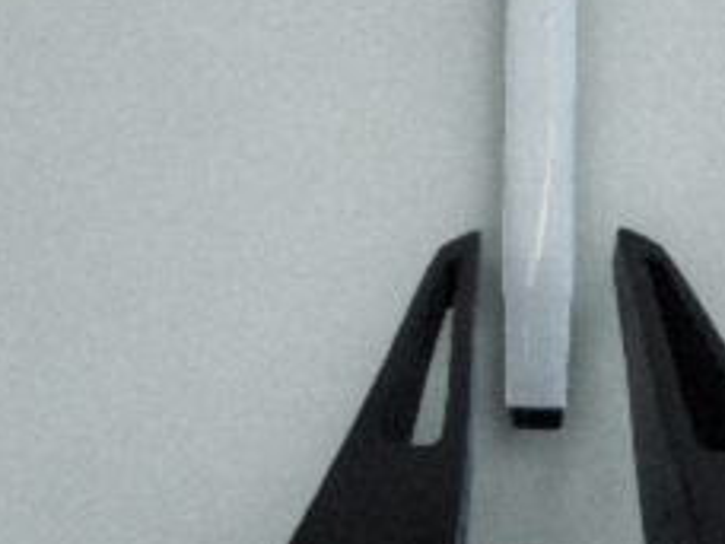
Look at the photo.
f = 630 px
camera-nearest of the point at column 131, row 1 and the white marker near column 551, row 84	white marker near column 551, row 84
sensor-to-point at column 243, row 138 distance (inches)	6.5
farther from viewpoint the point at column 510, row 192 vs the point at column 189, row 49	point at column 189, row 49
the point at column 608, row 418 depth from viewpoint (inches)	5.4
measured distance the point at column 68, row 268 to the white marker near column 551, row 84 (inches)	4.9
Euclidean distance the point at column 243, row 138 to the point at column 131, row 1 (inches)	1.9
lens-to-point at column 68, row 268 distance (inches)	6.8
